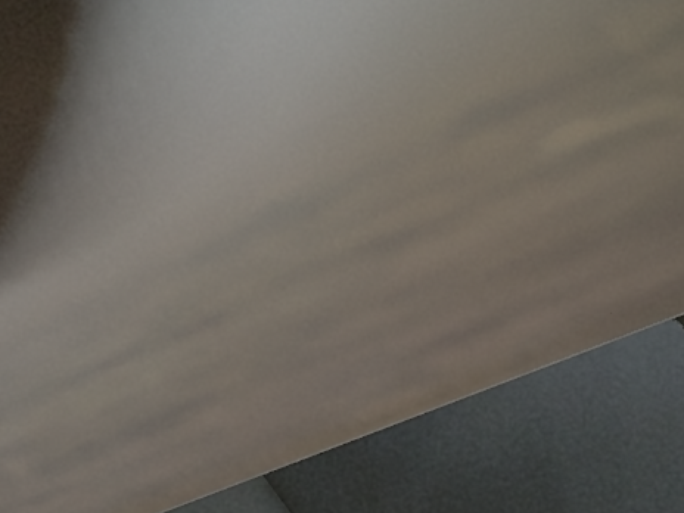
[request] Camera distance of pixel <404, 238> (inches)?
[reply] 6.5 inches
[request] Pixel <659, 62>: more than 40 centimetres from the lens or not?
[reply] no
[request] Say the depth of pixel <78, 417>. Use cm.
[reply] 18.9 centimetres
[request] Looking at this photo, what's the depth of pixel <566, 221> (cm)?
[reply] 16.0 centimetres
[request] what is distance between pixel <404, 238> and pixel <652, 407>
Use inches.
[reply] 21.6 inches
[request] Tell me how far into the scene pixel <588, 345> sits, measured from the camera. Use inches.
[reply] 6.6 inches
